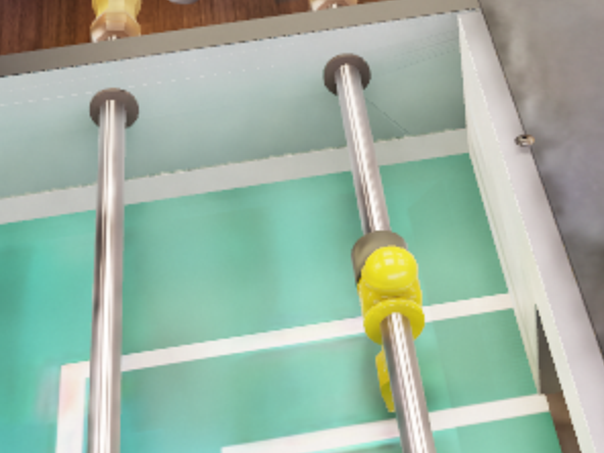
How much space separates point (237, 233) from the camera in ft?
3.222

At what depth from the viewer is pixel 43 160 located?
3.274ft

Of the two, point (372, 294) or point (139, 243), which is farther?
point (139, 243)

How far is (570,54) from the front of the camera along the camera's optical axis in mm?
892

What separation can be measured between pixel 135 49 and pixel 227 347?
7.97 inches

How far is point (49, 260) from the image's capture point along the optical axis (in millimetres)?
987

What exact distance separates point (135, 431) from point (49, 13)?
196.8 centimetres

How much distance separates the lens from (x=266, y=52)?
959 mm

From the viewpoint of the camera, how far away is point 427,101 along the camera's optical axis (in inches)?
39.04

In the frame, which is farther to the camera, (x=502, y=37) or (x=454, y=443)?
(x=502, y=37)

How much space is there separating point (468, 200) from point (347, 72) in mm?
115

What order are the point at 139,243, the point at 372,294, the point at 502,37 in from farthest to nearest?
1. the point at 139,243
2. the point at 502,37
3. the point at 372,294

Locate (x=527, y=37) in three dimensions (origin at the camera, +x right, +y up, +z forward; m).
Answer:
(0.138, 0.116, 0.912)

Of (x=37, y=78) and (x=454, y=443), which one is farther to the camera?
(x=37, y=78)

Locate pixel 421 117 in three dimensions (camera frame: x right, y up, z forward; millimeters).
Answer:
(79, 73, 1000)

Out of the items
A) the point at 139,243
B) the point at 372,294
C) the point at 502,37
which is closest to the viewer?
the point at 372,294

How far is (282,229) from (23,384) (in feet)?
0.628

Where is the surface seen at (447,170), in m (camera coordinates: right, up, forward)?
(0.098, 0.038, 1.005)

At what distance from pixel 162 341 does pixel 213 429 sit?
0.274 ft

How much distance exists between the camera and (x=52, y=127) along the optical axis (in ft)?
3.223

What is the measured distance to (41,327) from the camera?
0.937 m

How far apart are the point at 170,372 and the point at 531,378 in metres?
0.211

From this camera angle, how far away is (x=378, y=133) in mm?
1005
